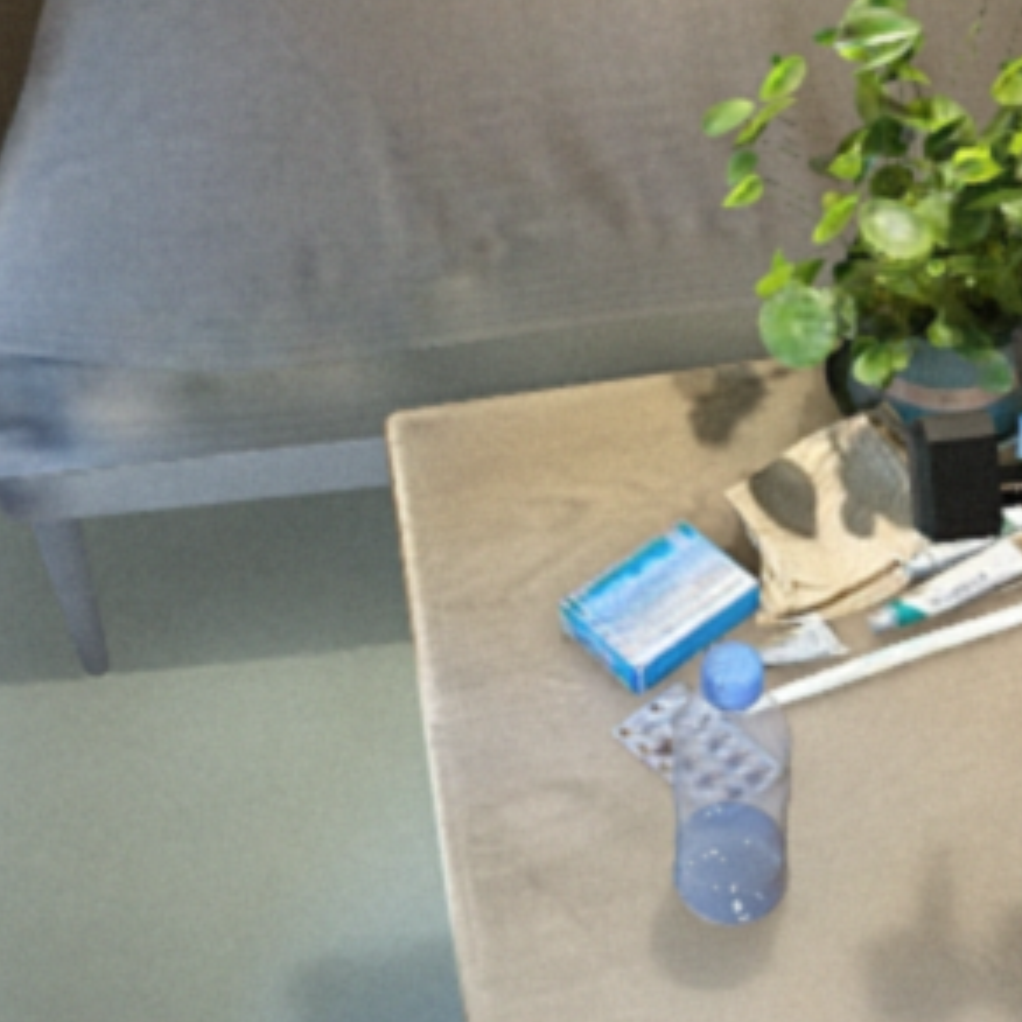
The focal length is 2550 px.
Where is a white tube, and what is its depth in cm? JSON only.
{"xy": [967, 575], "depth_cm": 162.3}
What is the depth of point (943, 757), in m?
1.547
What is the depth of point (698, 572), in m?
1.631
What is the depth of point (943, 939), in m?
1.462
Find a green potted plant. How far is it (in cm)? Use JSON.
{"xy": [922, 260], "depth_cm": 153.5}
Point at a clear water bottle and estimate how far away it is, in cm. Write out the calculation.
Location: (733, 778)
Endpoints: (675, 806), (786, 806)
Apparent size = 786 - 675 = 111 px
True size: about 6.1 cm
Depth = focal length * true size / apparent size = 2550 * 6.1 / 111 = 140.1 cm
